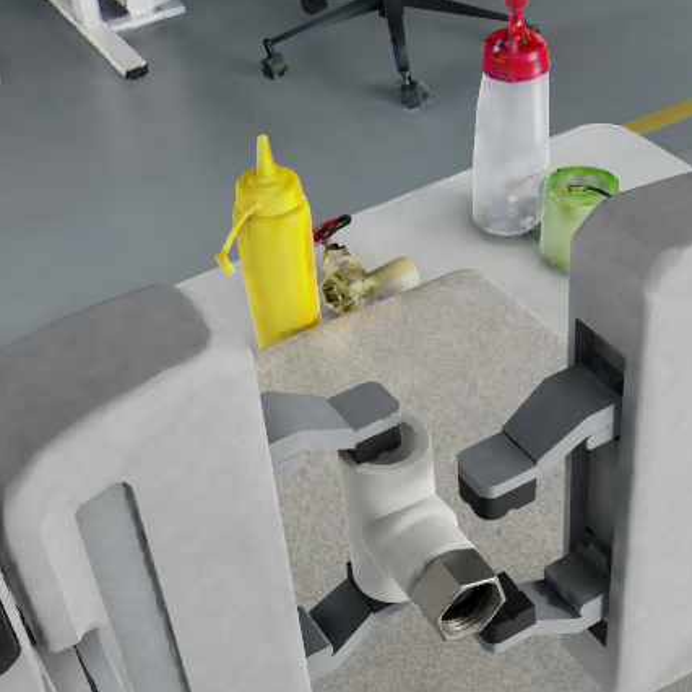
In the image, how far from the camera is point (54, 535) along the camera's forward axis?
296 millimetres

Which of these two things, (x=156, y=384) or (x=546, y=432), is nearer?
(x=156, y=384)

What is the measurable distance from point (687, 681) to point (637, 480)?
25.2 centimetres

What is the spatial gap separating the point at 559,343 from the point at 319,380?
0.156 meters

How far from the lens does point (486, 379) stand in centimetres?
74.8

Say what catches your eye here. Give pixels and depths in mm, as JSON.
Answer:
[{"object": "white tee pipe", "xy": [465, 593], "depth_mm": 364}, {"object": "yellow squeeze bottle", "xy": [289, 259], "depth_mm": 776}]

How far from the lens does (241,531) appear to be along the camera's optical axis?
0.335 metres

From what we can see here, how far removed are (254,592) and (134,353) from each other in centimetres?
9.1

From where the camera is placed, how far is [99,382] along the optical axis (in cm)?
29.3

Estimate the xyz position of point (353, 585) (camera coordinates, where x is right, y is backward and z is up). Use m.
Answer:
(0.002, -0.413, -0.083)

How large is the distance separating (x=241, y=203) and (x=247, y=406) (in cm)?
46.2

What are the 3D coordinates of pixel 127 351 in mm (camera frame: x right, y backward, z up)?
(-53, -300, -2)

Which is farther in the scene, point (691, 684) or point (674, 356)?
point (691, 684)

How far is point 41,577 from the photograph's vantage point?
0.968 feet

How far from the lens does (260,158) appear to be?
0.748 meters

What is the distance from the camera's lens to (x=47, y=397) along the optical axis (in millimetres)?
294

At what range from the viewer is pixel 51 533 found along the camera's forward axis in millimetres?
295
